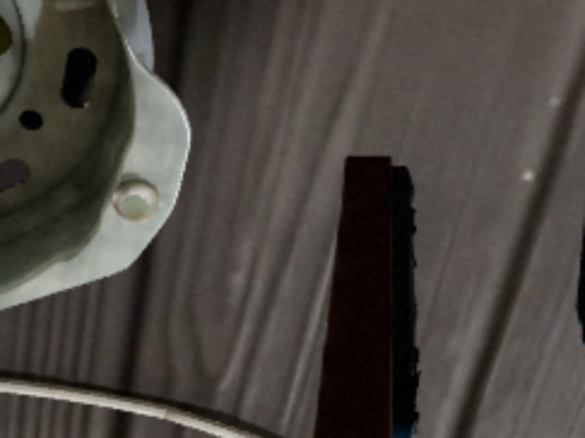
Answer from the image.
**Compute the depth of the surface at (376,133) in camera coordinates. Reply in plain English.**
The camera is 0.229 meters from the surface at (376,133).

**Quick sanity check: the surface at (32,429) more than 0.2 meters out from the camera? Answer yes or no.**
yes

**depth from camera for the surface at (477,191)
Reply in plain English.**
It's roughly 0.234 meters from the lens.

**Does the surface at (468,1) fall at a range of less than 0.5 meters from the camera? Answer yes or no.**
yes

